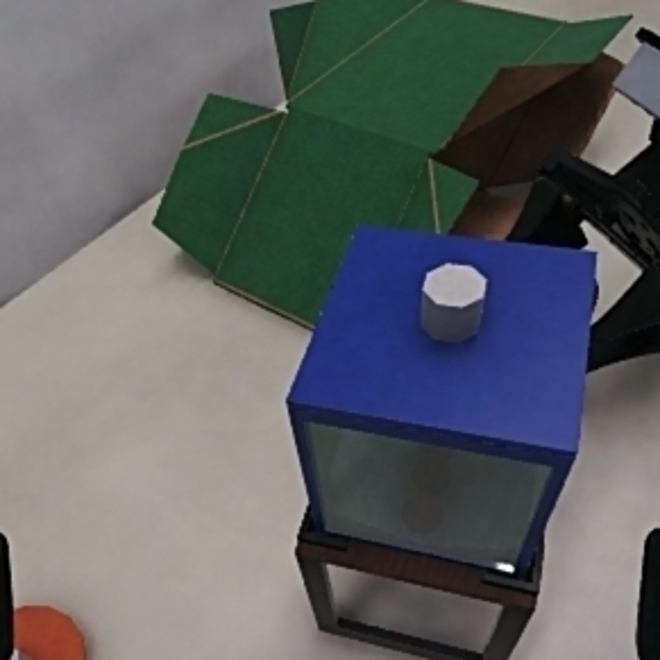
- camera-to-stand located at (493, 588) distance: 22.4 centimeters
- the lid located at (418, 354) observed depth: 19.5 centimeters
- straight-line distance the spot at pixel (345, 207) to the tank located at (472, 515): 31.0 centimeters
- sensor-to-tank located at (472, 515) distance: 20.4 centimeters
